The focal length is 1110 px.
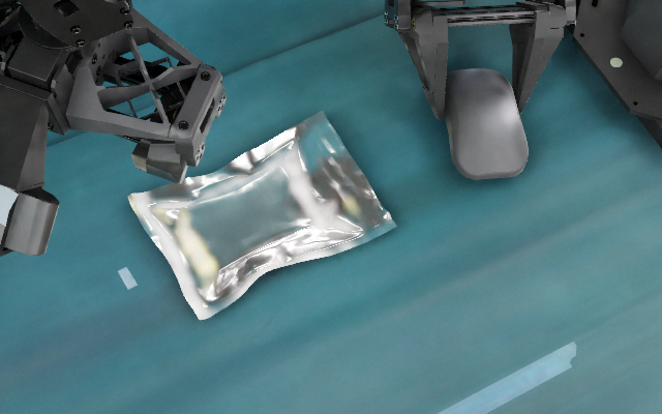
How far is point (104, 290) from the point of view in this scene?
833mm

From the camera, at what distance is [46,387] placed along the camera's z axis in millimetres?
791

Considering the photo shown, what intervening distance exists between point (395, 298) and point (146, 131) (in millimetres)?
348

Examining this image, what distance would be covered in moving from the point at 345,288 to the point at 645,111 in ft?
0.975

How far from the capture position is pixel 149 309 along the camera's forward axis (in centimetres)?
82.9

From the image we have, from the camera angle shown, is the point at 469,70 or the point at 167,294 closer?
the point at 167,294

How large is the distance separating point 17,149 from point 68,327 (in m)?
0.338

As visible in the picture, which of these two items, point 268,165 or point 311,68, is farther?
point 311,68

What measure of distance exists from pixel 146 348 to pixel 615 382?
0.352 m

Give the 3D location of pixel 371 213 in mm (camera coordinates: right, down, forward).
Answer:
(32, 5, 877)

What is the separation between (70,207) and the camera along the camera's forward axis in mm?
865

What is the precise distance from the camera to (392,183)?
2.964 feet

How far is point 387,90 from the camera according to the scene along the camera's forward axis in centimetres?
95.0

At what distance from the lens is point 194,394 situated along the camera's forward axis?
0.799 metres

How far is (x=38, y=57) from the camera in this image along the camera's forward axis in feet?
1.717

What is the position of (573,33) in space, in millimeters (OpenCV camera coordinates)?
(210, -150, 960)

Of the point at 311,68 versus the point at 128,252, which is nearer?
the point at 128,252
